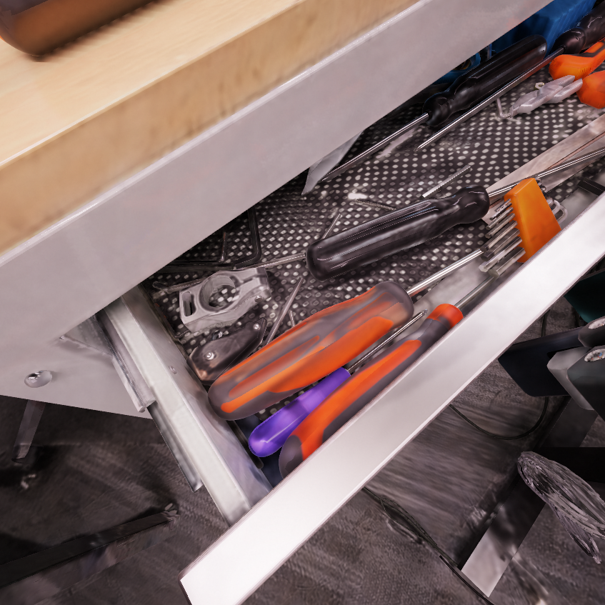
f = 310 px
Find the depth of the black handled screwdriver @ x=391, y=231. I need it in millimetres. Approx. 173 mm
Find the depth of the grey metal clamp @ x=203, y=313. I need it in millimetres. Approx. 174 mm
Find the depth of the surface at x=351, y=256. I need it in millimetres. Approx. 174 mm
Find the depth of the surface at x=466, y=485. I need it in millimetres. Approx. 761 mm
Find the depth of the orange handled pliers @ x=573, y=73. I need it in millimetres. Approx. 231 mm
